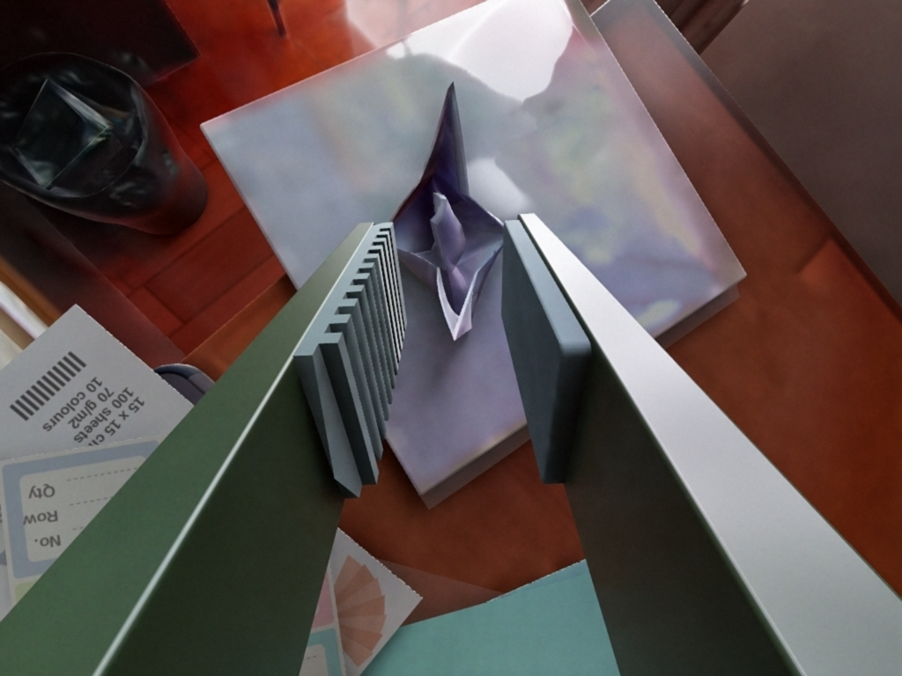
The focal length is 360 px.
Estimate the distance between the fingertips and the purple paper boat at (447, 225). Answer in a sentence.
The separation between the fingertips and the purple paper boat at (447, 225) measures 3.7 centimeters.
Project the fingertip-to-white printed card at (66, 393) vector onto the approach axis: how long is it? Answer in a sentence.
Depth-wise, along the approach, the white printed card at (66, 393) lies in front of the fingers by 1.0 centimeters.
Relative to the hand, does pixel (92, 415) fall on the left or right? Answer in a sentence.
With respect to the fingers, pixel (92, 415) is located on the left.
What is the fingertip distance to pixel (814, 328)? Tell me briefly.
The distance separating pixel (814, 328) from the fingertips is 18.9 centimeters.
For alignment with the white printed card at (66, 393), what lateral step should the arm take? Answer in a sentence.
Measured left/right from the fingertips, the white printed card at (66, 393) sits 11.9 centimeters to the left.
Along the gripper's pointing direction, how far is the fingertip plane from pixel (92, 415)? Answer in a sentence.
To be level with pixel (92, 415), the gripper must still advance 0.6 centimeters.
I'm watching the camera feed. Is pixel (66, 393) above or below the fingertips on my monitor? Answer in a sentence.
In the camera image, pixel (66, 393) is below the fingertips.
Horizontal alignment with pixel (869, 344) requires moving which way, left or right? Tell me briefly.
To grasp pixel (869, 344), the jaws have to slide right.
